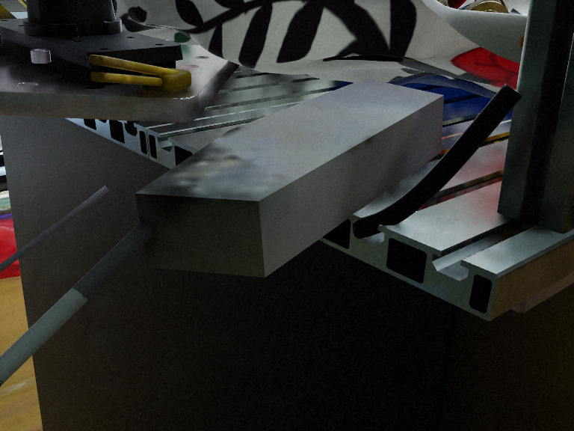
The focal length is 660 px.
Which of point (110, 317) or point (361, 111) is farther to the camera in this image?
point (110, 317)

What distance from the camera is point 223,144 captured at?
26.9 cm

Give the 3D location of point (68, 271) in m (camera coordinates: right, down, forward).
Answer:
(-0.251, 0.065, 0.752)

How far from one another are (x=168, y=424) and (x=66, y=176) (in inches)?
10.86

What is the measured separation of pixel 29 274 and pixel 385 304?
637mm

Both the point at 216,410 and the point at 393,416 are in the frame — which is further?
the point at 216,410

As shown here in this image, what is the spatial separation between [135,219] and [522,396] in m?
0.35

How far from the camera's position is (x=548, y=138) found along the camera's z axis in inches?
10.28

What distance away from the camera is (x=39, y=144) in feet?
2.39

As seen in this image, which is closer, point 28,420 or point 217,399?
point 217,399

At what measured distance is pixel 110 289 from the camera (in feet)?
2.19

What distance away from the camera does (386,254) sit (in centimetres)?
26.4

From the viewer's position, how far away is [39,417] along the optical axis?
1.26 metres

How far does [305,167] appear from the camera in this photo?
0.797 feet

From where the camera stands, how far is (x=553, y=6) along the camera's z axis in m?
0.24

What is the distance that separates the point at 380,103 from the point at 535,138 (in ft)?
0.25

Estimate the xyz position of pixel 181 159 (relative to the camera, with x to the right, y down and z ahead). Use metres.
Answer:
(-0.061, -0.032, 0.377)
